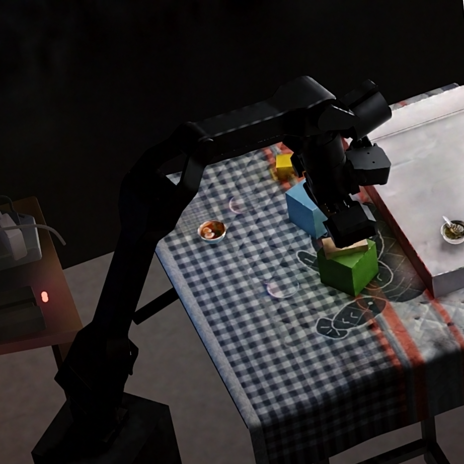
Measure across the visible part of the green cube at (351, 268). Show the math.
Physical size ≈ 8.4 cm
Edge pixels: (319, 274), (377, 265)
Apparent size = √((377 - 319)² + (274 - 265)²) = 59 px
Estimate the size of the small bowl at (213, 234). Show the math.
Physical size ≈ 4.1 cm
Edge pixels: (197, 232), (225, 232)
Apparent size = 225 - 197 = 28 px
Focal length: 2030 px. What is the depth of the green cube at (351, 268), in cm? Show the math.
Depth = focal length × physical size / apparent size = 2030 × 8.4 / 59 = 289.0 cm
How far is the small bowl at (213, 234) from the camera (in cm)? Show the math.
Depth = focal length × physical size / apparent size = 2030 × 4.1 / 28 = 297.2 cm
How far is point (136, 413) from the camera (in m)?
2.776
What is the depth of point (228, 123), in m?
2.580
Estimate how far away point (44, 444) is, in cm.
275.9
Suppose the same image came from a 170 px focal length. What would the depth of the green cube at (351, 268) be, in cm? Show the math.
Depth = focal length × physical size / apparent size = 170 × 8.4 / 59 = 24.2 cm
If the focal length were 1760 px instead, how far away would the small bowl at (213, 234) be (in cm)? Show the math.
Depth = focal length × physical size / apparent size = 1760 × 4.1 / 28 = 257.7 cm
